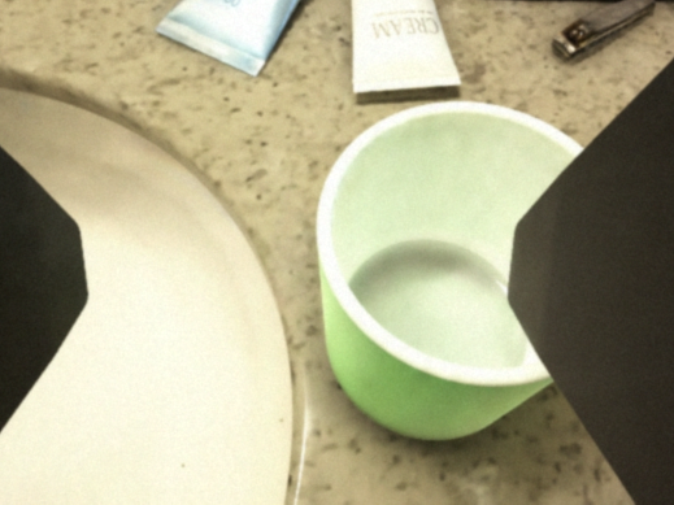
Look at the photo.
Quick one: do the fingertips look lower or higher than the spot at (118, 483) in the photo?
Higher.
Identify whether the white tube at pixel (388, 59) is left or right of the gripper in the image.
Right.
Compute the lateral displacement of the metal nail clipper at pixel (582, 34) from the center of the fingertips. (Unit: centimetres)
Right 12.2 cm.
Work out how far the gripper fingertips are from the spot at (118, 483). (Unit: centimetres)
28.0 cm.
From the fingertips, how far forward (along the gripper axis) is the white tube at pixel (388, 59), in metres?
0.205 m.
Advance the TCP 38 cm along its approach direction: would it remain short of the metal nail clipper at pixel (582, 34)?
No.
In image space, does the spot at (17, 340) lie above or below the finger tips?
Below.
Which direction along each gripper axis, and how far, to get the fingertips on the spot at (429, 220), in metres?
Right 0.042 m, down 0.047 m, forward 0.128 m.
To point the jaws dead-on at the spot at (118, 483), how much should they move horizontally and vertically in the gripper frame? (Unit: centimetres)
Left 8.9 cm, down 20.2 cm.
